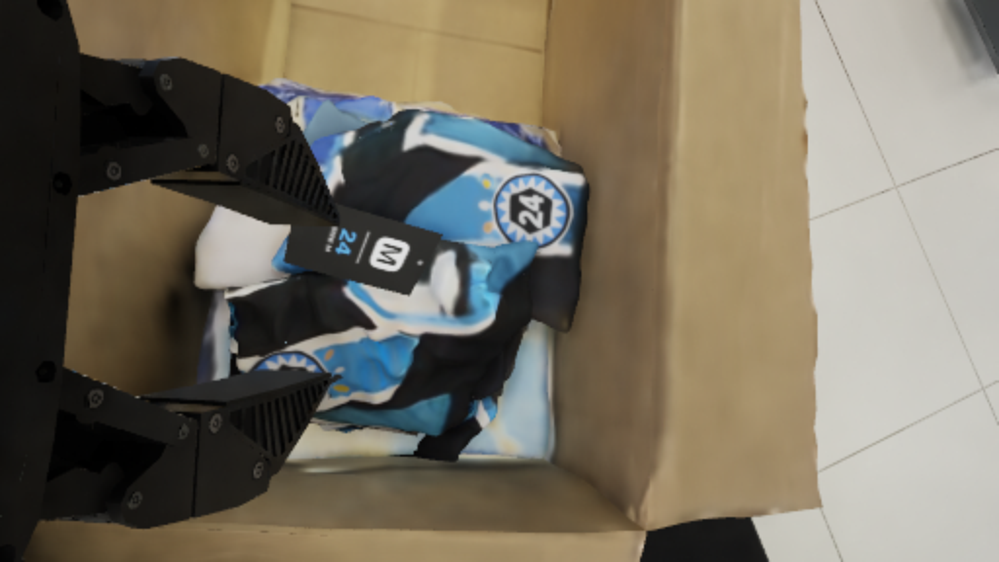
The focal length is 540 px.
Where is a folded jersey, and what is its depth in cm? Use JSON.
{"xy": [406, 340], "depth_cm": 40.1}
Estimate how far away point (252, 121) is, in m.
0.142
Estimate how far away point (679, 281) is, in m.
0.327
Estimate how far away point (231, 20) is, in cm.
48.6
